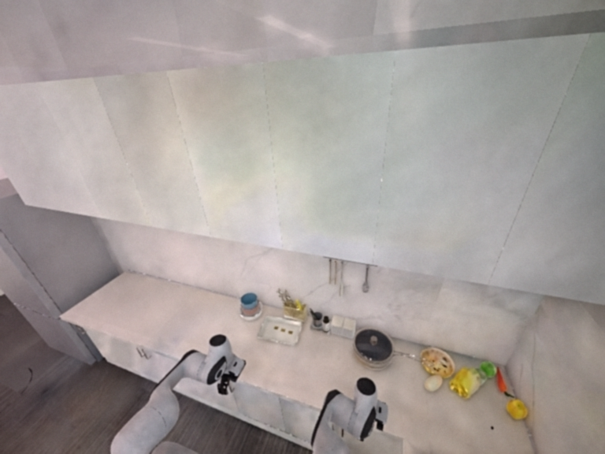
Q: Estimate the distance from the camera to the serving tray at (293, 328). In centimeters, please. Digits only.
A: 189
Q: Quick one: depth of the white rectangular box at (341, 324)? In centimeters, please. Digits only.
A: 178
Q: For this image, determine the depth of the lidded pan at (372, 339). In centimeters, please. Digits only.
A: 162
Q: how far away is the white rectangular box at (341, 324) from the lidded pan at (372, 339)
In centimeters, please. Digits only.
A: 24
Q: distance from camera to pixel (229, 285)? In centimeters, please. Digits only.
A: 216
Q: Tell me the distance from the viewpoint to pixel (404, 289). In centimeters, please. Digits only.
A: 157
